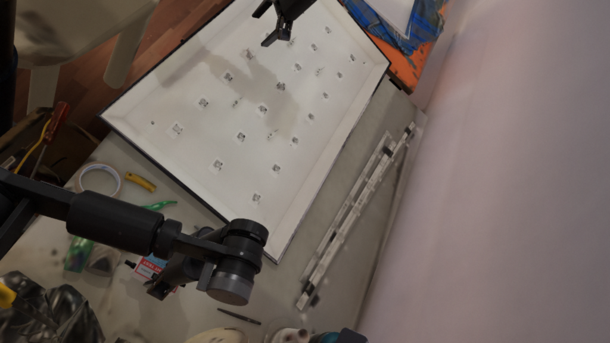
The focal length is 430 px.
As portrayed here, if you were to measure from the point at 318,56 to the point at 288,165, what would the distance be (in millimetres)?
428

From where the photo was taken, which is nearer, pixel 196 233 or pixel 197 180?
pixel 196 233

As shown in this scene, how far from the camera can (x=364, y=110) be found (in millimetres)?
1400

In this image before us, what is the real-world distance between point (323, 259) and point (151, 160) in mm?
498

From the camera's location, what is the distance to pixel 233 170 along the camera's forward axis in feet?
3.495

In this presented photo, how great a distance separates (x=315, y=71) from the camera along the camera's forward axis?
53.31 inches

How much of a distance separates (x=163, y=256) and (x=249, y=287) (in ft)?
0.378

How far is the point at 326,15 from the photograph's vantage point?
1471 mm

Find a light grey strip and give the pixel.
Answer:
(329, 248)

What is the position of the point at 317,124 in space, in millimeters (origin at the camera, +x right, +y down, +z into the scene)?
(39, -143, 1287)

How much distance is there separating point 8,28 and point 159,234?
0.606 m

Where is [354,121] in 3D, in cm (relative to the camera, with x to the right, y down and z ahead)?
(15.8, -15.8, 135.5)

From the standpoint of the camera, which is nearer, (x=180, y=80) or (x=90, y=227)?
(x=90, y=227)

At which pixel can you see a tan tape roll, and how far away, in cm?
(102,164), 87.9 cm

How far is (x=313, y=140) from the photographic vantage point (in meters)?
1.255

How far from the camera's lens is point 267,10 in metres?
1.313

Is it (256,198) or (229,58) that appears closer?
(256,198)

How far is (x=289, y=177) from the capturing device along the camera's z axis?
115.9cm

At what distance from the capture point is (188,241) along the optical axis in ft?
1.761
